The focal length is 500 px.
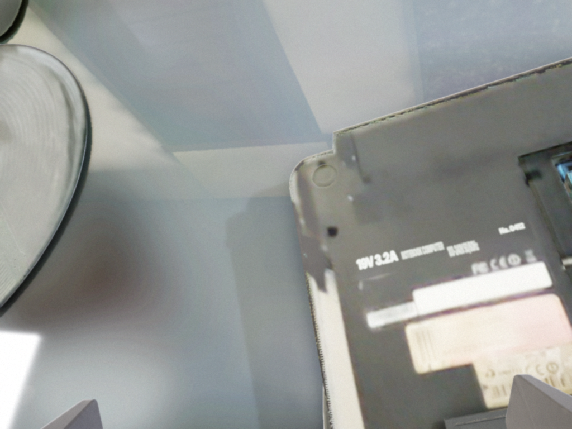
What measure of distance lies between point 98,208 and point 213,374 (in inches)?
7.11

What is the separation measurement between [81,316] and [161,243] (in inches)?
3.11

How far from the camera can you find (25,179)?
0.451 meters

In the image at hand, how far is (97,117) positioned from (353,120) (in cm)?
24.5

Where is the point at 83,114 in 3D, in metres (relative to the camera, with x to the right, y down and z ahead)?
(-0.189, -0.094, 0.463)

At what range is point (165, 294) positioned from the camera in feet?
1.154

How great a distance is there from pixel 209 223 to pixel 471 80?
0.213m

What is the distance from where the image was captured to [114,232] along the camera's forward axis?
0.393 meters

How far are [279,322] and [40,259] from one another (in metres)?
0.218

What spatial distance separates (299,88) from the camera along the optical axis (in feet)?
1.301

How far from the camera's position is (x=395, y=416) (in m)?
0.237

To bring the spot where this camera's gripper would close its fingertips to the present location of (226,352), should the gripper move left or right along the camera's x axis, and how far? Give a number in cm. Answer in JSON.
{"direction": "left", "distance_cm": 4.2}

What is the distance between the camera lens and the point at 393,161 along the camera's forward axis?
0.956ft

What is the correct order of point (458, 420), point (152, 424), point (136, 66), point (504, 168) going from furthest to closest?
point (136, 66), point (152, 424), point (504, 168), point (458, 420)

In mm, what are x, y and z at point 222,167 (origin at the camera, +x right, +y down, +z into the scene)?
(-49, -37, 386)

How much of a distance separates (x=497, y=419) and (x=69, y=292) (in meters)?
0.307

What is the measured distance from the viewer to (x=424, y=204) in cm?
27.5

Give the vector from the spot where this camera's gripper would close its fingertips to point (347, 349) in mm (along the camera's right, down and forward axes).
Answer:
(28, 28, 149)

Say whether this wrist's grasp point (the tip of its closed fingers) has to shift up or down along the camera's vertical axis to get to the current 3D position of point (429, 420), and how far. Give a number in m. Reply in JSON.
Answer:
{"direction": "down", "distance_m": 0.054}

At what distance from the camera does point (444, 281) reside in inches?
10.03

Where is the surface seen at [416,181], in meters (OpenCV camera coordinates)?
(0.074, -0.019, 0.282)

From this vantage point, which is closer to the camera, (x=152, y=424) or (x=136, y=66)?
(x=152, y=424)

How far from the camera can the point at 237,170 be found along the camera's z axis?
1.248 ft

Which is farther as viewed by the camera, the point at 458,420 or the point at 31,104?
the point at 31,104

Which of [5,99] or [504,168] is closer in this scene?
[504,168]

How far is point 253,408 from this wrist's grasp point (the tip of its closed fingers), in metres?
0.204

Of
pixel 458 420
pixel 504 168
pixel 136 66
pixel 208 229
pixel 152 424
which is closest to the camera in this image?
pixel 458 420
